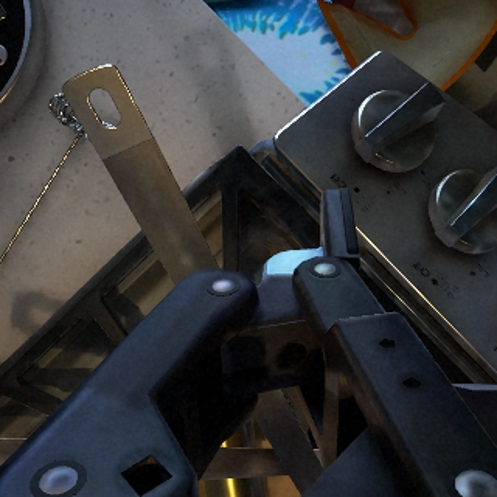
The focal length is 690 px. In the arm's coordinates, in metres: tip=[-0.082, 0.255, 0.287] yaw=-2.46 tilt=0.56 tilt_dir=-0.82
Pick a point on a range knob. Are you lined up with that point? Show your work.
Range knob: pixel (392, 125)
Going straight down, the gripper lands at: (364, 266)
Offset right in the picture: about 0.014 m
Offset up in the picture: about 0.080 m
Picture right, in the arm's axes = (cos(yaw), sin(yaw)) = (cos(-2.46), sin(-2.46)) = (-0.777, -0.630)
Picture up, in the arm's axes = (-sin(yaw), cos(yaw)) = (0.630, -0.777)
Move = offset right * picture right + offset up * picture up = 0.014 * (-0.777, -0.630) + 0.080 * (0.630, -0.777) = (0.040, -0.071) m
Target = tip + move = (-0.082, 0.255) + (0.040, -0.071) = (-0.042, 0.184) m
Length of the move = sqrt(0.040^2 + (-0.071)^2) = 0.081 m
Lined up (within 0.02 m)? 0.081 >= 0.02, so no
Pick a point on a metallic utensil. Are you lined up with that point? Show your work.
Metallic utensil: pixel (139, 166)
Going straight down, the gripper lands at: (364, 266)
Offset right in the picture: about -0.090 m
Offset up in the picture: about 0.027 m
Picture right, in the arm's axes = (cos(yaw), sin(yaw)) = (cos(-2.46), sin(-2.46)) = (-0.777, -0.630)
Picture up, in the arm's axes = (-sin(yaw), cos(yaw)) = (0.630, -0.777)
Move = offset right * picture right + offset up * picture up = -0.090 * (-0.777, -0.630) + 0.027 * (0.630, -0.777) = (0.087, 0.036) m
Target = tip + move = (-0.082, 0.255) + (0.087, 0.036) = (0.005, 0.291) m
Length of the move = sqrt(0.087^2 + 0.036^2) = 0.094 m
Lined up (within 0.02 m)? 0.094 >= 0.02, so no
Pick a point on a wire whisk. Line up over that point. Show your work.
Wire whisk: pixel (59, 168)
Going straight down, the gripper lands at: (364, 266)
Offset right in the picture: about -0.193 m
Offset up in the picture: about 0.062 m
Picture right, in the arm's axes = (cos(yaw), sin(yaw)) = (cos(-2.46), sin(-2.46)) = (-0.777, -0.630)
Picture up, in the arm's axes = (-sin(yaw), cos(yaw)) = (0.630, -0.777)
Move = offset right * picture right + offset up * picture up = -0.193 * (-0.777, -0.630) + 0.062 * (0.630, -0.777) = (0.189, 0.073) m
Target = tip + move = (-0.082, 0.255) + (0.189, 0.073) = (0.107, 0.328) m
Length of the move = sqrt(0.189^2 + 0.073^2) = 0.203 m
Lined up before the move (within 0.02 m)? 0.203 >= 0.02, so no
